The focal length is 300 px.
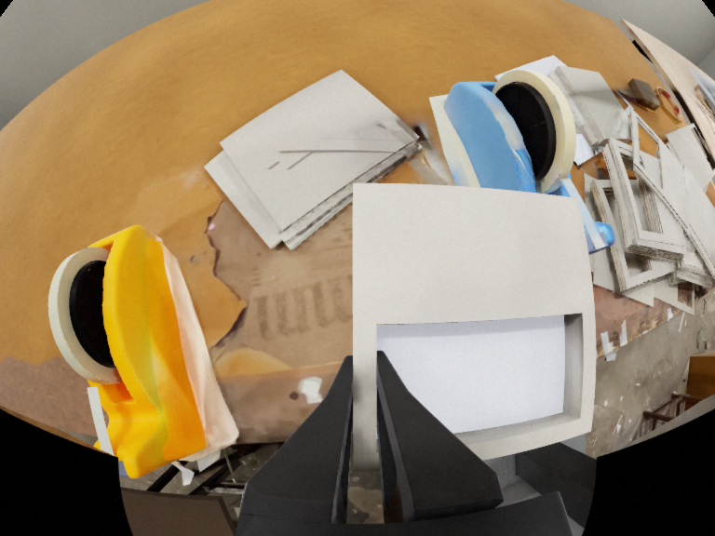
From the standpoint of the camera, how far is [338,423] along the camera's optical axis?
0.242ft

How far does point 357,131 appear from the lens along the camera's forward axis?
10.14 inches

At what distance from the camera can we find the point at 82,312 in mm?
142

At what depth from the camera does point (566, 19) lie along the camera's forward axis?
1.144 ft

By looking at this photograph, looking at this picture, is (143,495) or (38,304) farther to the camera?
(143,495)

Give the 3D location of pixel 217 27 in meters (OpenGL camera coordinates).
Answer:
(-0.213, 0.365, -0.319)

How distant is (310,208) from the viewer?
9.50 inches

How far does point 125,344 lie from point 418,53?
1.362 feet

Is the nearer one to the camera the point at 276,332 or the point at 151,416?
the point at 151,416

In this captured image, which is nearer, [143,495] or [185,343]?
[185,343]

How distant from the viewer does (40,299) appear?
0.768ft

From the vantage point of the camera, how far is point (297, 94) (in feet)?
0.879

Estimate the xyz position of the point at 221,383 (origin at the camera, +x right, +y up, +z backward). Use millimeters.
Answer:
(-115, -98, -223)

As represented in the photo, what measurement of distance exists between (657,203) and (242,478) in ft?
4.676

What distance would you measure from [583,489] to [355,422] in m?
0.730

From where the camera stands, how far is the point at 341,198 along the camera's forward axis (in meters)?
0.248
